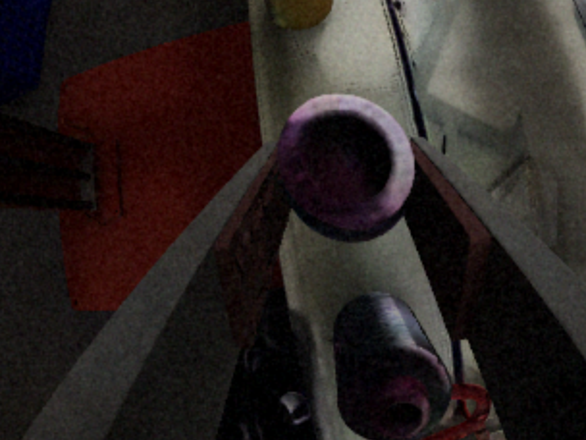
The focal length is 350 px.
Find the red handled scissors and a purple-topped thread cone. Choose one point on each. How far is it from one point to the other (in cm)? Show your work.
Red handled scissors: pixel (453, 433), depth ≈ 18.6 cm
Purple-topped thread cone: pixel (338, 184), depth ≈ 6.9 cm
Difference across the image ≈ 19.3 cm
Depth difference = 18.6 - 6.9 = 11.7 cm
Straight-line distance = √(difference across the image² + depth difference²) = √(19.3² + 11.7²) = 22.6 cm
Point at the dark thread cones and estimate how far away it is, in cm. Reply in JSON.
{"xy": [413, 390], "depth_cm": 10.4}
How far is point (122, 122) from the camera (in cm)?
65.3
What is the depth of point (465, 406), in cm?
19.8
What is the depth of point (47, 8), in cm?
97.9
